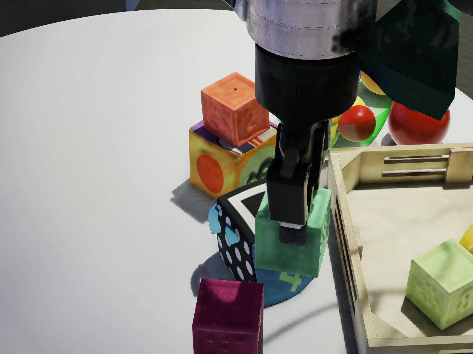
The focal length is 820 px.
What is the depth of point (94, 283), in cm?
84.4
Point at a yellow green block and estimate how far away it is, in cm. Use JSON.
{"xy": [445, 287], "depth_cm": 75.1}
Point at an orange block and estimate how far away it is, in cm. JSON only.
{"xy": [245, 118], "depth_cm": 87.6}
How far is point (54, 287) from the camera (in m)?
0.84
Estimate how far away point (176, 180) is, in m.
0.97
